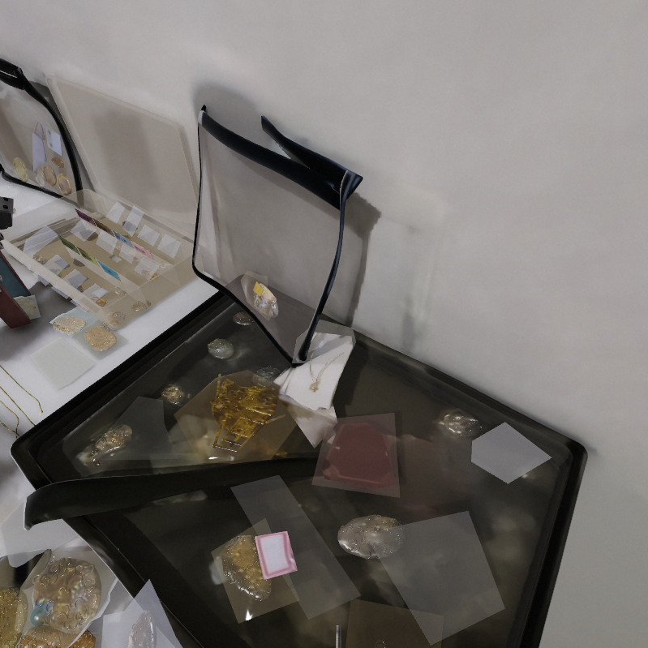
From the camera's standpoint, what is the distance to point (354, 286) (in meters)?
0.379

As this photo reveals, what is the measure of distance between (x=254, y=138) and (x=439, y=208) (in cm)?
18.2

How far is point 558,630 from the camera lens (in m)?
0.536

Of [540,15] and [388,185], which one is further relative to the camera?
[388,185]

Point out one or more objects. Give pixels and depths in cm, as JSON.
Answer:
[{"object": "clear compartment box", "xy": [92, 232], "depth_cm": 52.2}, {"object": "clear pouch", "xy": [246, 242], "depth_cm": 34.5}]

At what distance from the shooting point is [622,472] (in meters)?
0.311

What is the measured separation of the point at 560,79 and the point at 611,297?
0.131 metres

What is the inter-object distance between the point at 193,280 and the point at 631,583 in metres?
0.613

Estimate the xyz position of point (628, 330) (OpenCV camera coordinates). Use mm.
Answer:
(199, 7, 248)

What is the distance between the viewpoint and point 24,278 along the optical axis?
0.482 meters

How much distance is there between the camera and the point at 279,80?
11.80 inches

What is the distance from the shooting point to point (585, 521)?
14.56 inches

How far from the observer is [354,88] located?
0.268 meters

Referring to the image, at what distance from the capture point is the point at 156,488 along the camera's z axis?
0.266 meters

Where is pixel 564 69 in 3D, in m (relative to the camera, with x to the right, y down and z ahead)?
(0.120, -0.125, 0.200)

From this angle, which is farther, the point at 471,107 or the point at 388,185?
the point at 388,185

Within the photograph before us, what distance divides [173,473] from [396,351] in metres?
0.234

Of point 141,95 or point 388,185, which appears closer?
point 388,185
